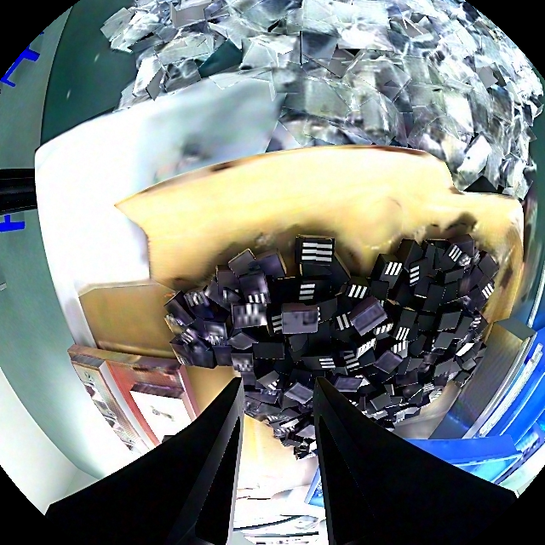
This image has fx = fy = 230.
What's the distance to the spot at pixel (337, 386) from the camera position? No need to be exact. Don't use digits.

five inches

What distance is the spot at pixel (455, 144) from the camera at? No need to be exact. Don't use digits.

three inches

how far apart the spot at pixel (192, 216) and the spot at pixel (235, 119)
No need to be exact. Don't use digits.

two inches

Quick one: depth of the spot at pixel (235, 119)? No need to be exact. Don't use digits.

four inches

